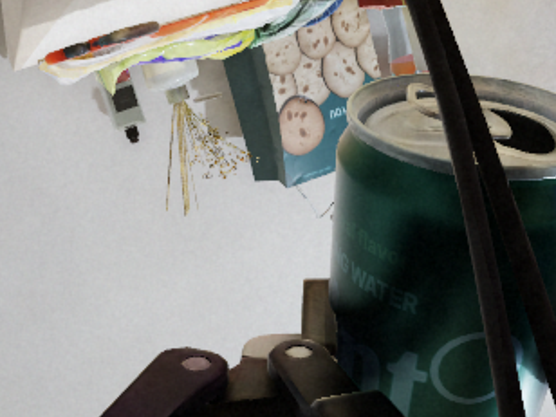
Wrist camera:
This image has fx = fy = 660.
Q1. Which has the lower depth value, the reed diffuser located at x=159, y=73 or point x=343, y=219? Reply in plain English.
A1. Point x=343, y=219 is nearer the lens.

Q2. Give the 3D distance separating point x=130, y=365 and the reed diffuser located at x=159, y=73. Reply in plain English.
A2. It comes to 48.9 centimetres.

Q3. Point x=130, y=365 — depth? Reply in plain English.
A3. Point x=130, y=365 sits about 105.0 centimetres away.

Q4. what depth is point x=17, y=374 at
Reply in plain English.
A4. Maybe 97.7 centimetres.

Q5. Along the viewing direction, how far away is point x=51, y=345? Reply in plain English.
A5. About 99.2 centimetres.

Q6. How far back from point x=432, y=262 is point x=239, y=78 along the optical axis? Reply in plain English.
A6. About 83.4 centimetres further away.

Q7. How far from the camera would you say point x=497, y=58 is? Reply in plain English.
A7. I'd estimate 58.6 centimetres.

